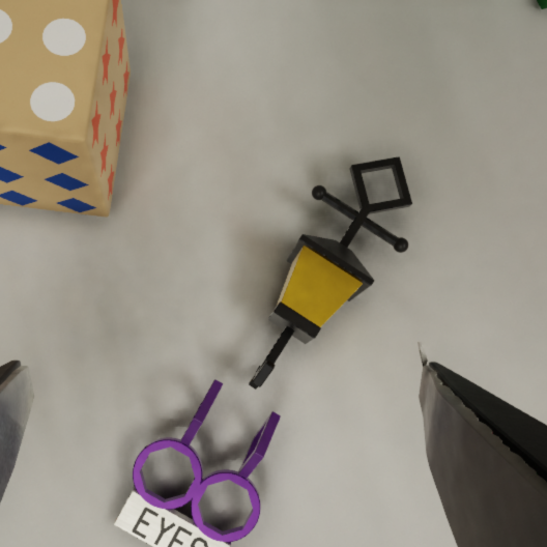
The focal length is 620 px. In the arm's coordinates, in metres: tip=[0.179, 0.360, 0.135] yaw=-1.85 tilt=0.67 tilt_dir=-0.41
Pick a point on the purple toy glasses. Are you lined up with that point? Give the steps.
Purple toy glasses: pixel (146, 516)
Going straight down, the gripper lands at: (207, 402)
Gap right in the picture ≈ -0.016 m
Gap up in the picture ≈ -0.034 m
Picture right, in the arm's axes = (cos(yaw), sin(yaw)) = (cos(-1.85), sin(-1.85)) = (-0.276, -0.961)
Picture up, in the arm's axes = (-sin(yaw), cos(yaw)) = (0.961, -0.276)
Move = gap right · picture right + gap up · picture up = -0.016 · (-0.276, -0.961) + (-0.034) · (0.961, -0.276) = (-0.028, 0.025) m
Target = tip + move = (0.179, 0.360) + (-0.028, 0.025) = (0.151, 0.385) m
Length of the move = √((-0.028)² + 0.025²) = 0.038 m
Lined up (within 0.02 m)? 0.038 ≥ 0.02, so no
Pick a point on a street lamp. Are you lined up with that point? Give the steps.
Street lamp: pixel (332, 271)
Going straight down, the gripper lands at: (207, 402)
Gap right in the picture ≈ 0.038 m
Gap up in the picture ≈ 0.039 m
Picture right, in the arm's axes = (cos(yaw), sin(yaw)) = (cos(-1.85), sin(-1.85)) = (-0.276, -0.961)
Picture up, in the arm's axes = (-sin(yaw), cos(yaw)) = (0.961, -0.276)
Move = gap right · picture right + gap up · picture up = 0.038 · (-0.276, -0.961) + 0.039 · (0.961, -0.276) = (0.027, -0.047) m
Target = tip + move = (0.179, 0.360) + (0.027, -0.047) = (0.206, 0.313) m
Length of the move = √(0.027² + (-0.047)²) = 0.054 m
Lined up (within 0.02 m)? 0.054 ≥ 0.02, so no
